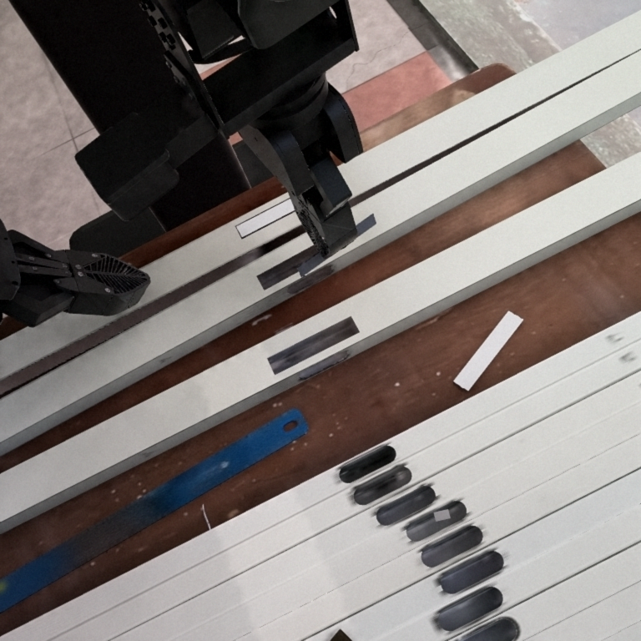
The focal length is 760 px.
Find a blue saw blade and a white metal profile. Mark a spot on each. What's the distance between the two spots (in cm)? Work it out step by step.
Blue saw blade: at (118, 524), depth ≈ 59.7 cm
White metal profile: at (584, 199), depth ≈ 62.4 cm
Offset across the image ≈ 45.7 cm
Depth offset = 62.4 - 59.7 = 2.7 cm
Total distance = sqrt(offset across the image^2 + depth offset^2) = sqrt(45.7^2 + 2.7^2) = 45.8 cm
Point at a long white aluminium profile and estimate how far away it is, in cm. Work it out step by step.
Pixel: (558, 395)
Opposite edges: (344, 490), (357, 514)
Size in the image = sqrt((357 - 344)^2 + (514 - 490)^2) = 27 px
Actual size ≈ 2.0 cm
Depth = focal length * actual size / size in the image = 760 * 2.0 / 27 = 56.3 cm
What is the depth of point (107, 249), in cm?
146.3
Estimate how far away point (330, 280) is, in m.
0.664
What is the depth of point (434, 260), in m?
0.628
